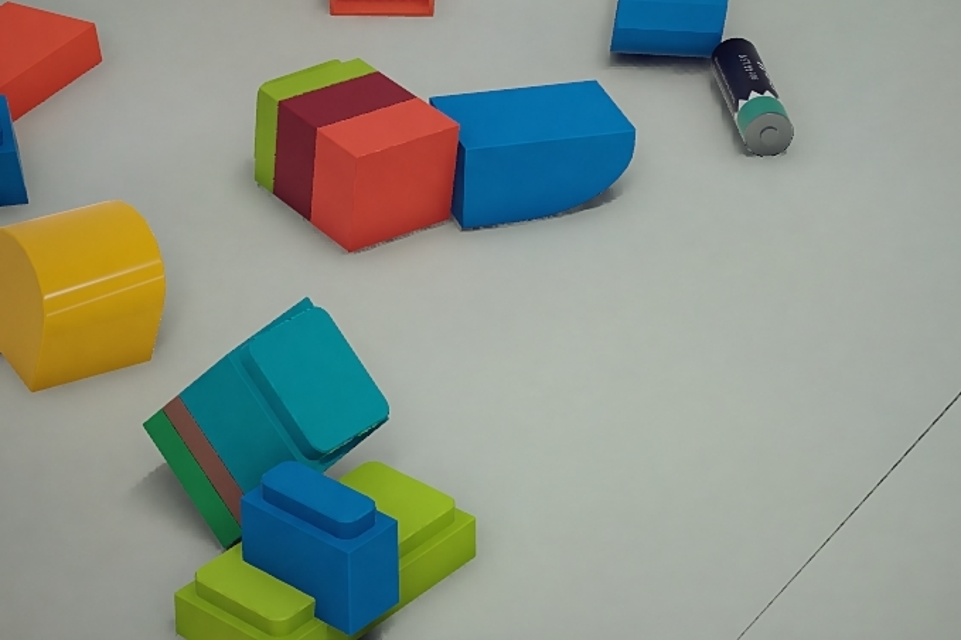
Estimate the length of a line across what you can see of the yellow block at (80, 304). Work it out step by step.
True size ≈ 4.4 cm
Endpoints: (58, 212), (98, 374)
Apparent size = √((98 − 58)² + (374 − 212)²) = 167 px
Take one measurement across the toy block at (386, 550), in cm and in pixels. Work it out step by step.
True size ≈ 5.7 cm
Endpoints: (228, 550), (475, 550)
Apparent size = 475 − 228 = 247 px
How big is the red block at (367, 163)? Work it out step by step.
True size ≈ 6.1 cm
Endpoints: (257, 90), (448, 217)
Apparent size = √((448 − 257)² + (217 − 90)²) = 229 px
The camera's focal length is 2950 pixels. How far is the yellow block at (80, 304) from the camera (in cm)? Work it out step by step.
Distance from the camera = focal length × true size / apparent size = 2950 × 4.4 / 167 = 77.7 cm
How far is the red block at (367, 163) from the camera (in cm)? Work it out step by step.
Distance from the camera = focal length × true size / apparent size = 2950 × 6.1 / 229 = 78.6 cm
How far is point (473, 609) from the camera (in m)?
0.644
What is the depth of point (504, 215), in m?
0.788
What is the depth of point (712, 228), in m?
0.790
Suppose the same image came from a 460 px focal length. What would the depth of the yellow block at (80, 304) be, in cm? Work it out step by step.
Distance from the camera = focal length × true size / apparent size = 460 × 4.4 / 167 = 12.1 cm
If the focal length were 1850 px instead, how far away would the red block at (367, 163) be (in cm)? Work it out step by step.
Distance from the camera = focal length × true size / apparent size = 1850 × 6.1 / 229 = 49.3 cm
